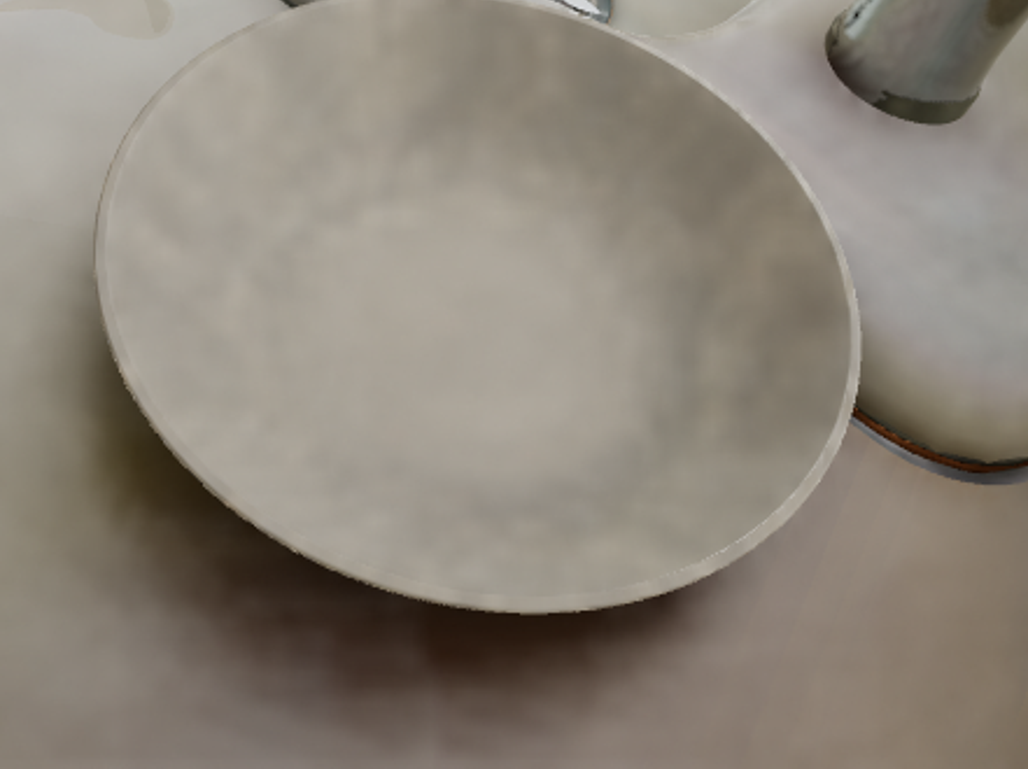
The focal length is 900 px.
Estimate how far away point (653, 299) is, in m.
0.197
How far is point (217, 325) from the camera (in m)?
0.164
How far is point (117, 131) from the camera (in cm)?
20.4
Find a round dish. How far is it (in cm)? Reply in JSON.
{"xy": [500, 297], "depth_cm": 19.3}
